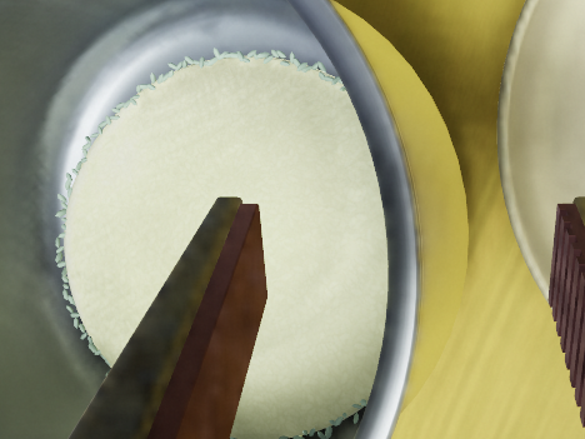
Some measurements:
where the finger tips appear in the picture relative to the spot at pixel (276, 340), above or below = Above
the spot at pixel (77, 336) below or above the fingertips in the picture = Below
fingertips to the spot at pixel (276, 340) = Left 0.050 m, then down 0.121 m, then forward 0.125 m
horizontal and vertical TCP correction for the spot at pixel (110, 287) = Left 0.122 m, then down 0.114 m
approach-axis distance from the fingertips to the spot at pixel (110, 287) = 0.152 m
